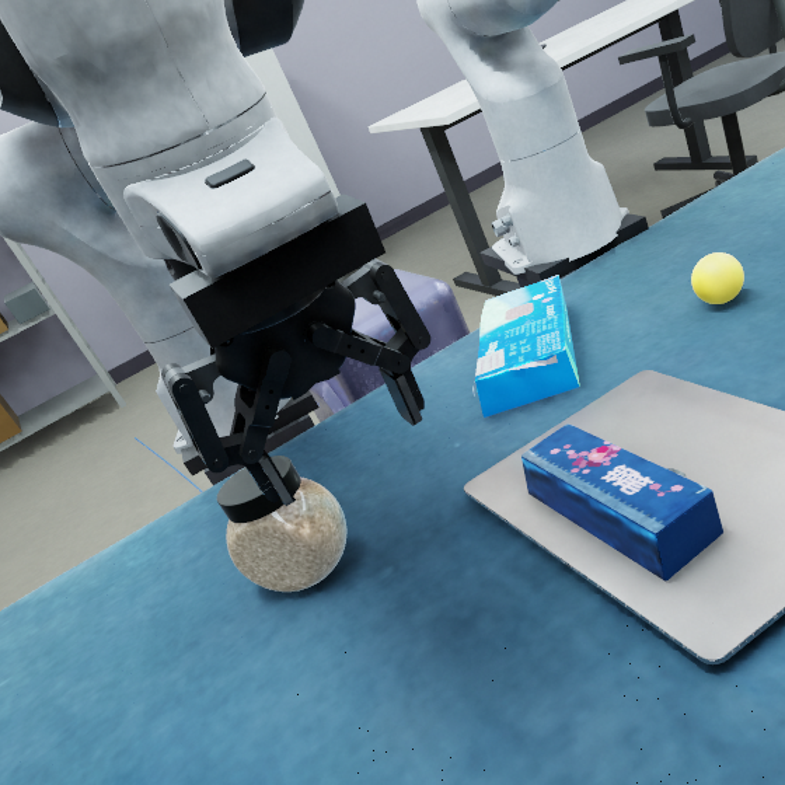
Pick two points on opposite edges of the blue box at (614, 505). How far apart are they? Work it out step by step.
Real size ≈ 6.4 cm
Edge pixels: (595, 536), (645, 458)
Size in pixels = √((645 − 595)² + (536 − 458)²) = 93 px
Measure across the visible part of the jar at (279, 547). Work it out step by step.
Real size ≈ 9.5 cm
Edge pixels: (240, 571), (341, 510)
Size in pixels = √((341 − 240)² + (571 − 510)²) = 118 px
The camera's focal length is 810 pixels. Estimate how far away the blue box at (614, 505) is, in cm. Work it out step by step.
Distance = focal length × real size ÷ size in pixels = 810 × 6.4 ÷ 93 = 55.7 cm
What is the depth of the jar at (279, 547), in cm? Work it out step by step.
Distance = focal length × real size ÷ size in pixels = 810 × 9.5 ÷ 118 = 65.2 cm
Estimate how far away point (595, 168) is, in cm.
106.4
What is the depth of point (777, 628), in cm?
46.3
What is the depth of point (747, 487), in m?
0.555
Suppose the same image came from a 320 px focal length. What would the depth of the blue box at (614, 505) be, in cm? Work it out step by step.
Distance = focal length × real size ÷ size in pixels = 320 × 6.4 ÷ 93 = 22.0 cm
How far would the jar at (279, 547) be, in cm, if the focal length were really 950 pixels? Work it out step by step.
Distance = focal length × real size ÷ size in pixels = 950 × 9.5 ÷ 118 = 76.5 cm
